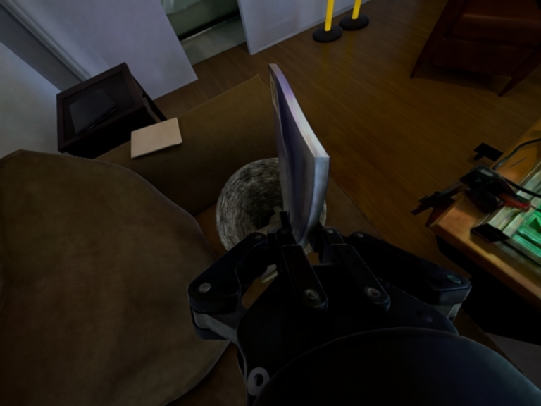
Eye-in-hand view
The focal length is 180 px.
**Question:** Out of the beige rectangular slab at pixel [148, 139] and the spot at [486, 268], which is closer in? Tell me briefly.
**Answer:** The spot at [486, 268] is nearer.

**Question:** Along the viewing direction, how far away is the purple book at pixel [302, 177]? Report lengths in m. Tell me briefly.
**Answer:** It's roughly 0.125 m from the lens.

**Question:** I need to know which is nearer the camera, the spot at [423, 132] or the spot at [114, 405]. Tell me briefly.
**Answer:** Should be the spot at [114, 405].

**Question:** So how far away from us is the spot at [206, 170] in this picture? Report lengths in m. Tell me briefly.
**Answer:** About 0.718 m.

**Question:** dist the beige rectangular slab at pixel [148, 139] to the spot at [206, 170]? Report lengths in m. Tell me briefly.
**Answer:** Close to 0.218 m.

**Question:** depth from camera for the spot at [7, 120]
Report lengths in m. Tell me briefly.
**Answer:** Its depth is about 0.751 m.

